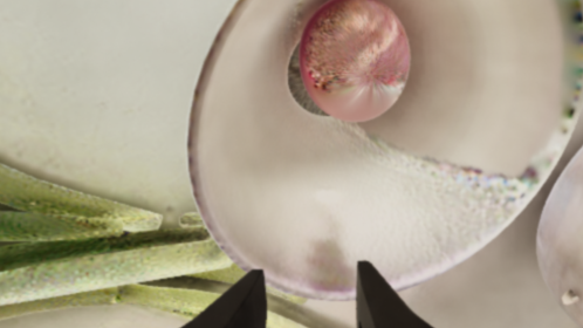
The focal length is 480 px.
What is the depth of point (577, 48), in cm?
15.2
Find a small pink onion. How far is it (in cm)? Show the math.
Position in the image: (372, 47)
Opposite edges: (298, 57), (410, 57)
Span in the image = 410 - 298 = 112 px
Real span ~ 4.2 cm
Distance = focal length * real span / span in the image = 480 * 4.2 / 112 = 18.0 cm
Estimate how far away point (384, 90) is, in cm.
17.6
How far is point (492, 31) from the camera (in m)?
0.167
